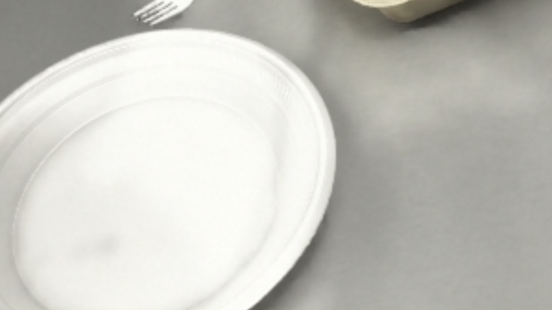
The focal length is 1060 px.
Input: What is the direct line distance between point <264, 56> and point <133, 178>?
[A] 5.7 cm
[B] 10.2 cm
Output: [B]
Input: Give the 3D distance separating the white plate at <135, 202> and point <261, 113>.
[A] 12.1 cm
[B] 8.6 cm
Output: [B]
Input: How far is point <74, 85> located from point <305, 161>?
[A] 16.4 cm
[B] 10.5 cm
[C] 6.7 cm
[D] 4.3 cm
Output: [A]
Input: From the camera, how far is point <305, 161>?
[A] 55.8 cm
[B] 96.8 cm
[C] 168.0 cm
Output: [A]
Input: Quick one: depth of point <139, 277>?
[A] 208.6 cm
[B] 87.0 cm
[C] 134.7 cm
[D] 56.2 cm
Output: [D]
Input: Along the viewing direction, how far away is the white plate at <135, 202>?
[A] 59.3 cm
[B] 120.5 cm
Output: [A]
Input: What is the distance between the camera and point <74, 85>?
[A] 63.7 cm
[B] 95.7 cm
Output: [A]
